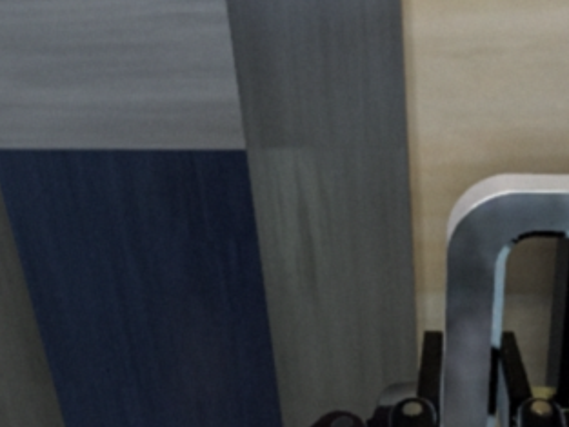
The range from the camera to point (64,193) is 128 cm.
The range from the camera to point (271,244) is 110 cm.
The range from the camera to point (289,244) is 109 cm.
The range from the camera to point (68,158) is 125 cm.
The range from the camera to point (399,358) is 106 cm.
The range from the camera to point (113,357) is 139 cm.
